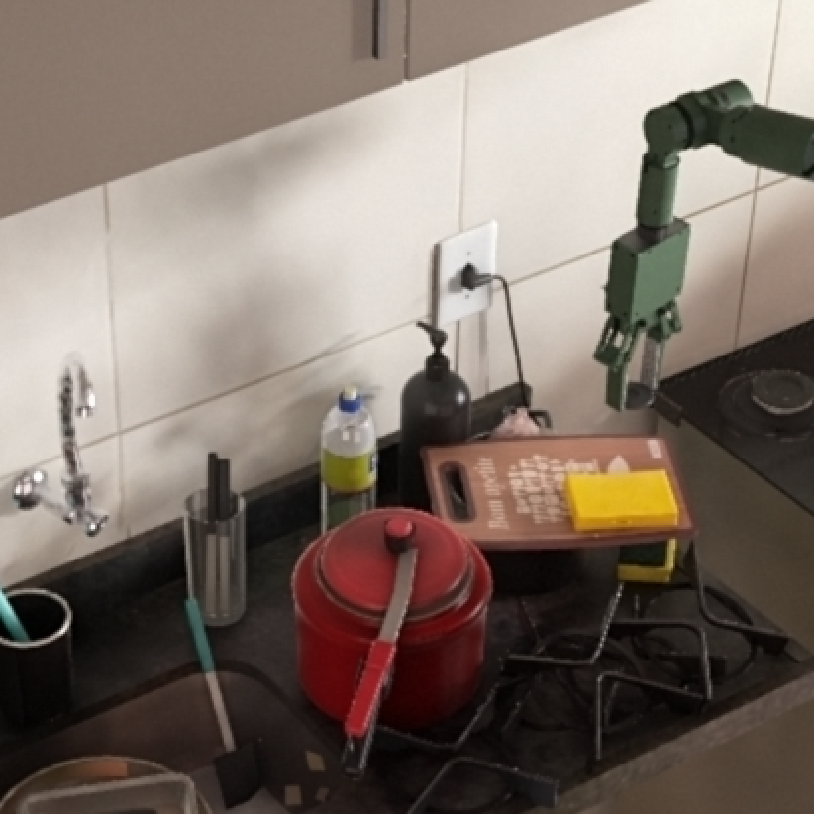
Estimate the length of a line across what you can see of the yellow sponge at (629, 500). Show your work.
True size ≈ 12.1 cm
Edge pixels: (568, 502), (673, 499)
Apparent size = √((673 − 568)² + (502 − 499)²) = 105 px
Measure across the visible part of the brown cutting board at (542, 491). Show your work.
True size ≈ 30.1 cm
Edge pixels: (429, 496), (685, 486)
Apparent size = √((685 − 429)² + (496 − 486)²) = 256 px
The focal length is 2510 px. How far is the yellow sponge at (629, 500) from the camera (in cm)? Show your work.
Distance = focal length × true size ÷ apparent size = 2510 × 12.1 ÷ 105 = 289.2 cm
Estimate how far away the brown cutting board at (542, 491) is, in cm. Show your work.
Distance = focal length × true size ÷ apparent size = 2510 × 30.1 ÷ 256 = 295.1 cm
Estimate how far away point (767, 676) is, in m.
2.865
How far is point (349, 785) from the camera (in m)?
2.741
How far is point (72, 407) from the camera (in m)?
2.665
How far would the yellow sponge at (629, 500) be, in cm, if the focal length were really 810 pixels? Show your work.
Distance = focal length × true size ÷ apparent size = 810 × 12.1 ÷ 105 = 93.3 cm
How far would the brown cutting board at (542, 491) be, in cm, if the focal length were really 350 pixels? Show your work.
Distance = focal length × true size ÷ apparent size = 350 × 30.1 ÷ 256 = 41.2 cm
